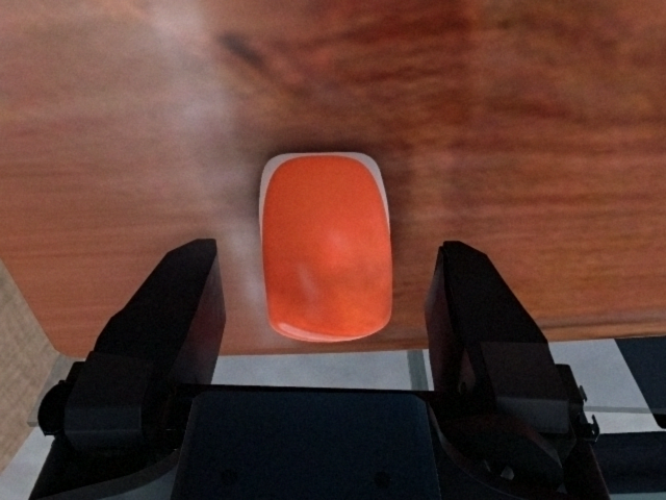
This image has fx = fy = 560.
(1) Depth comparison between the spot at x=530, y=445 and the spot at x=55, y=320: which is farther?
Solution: Seen from the camera, of the spot at x=530, y=445 and the spot at x=55, y=320 the further one is the spot at x=55, y=320.
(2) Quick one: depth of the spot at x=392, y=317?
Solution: The spot at x=392, y=317 sits 18.5 centimeters from the camera.
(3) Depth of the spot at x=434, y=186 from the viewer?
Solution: The depth of the spot at x=434, y=186 is 15.3 centimeters.
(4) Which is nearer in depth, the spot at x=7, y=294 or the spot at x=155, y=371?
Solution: Weighing the spot at x=7, y=294 against the spot at x=155, y=371 for camera distance, the nearer is the spot at x=155, y=371.
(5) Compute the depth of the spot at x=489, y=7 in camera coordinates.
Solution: In camera coordinates, the spot at x=489, y=7 has a depth of 12.4 centimeters.
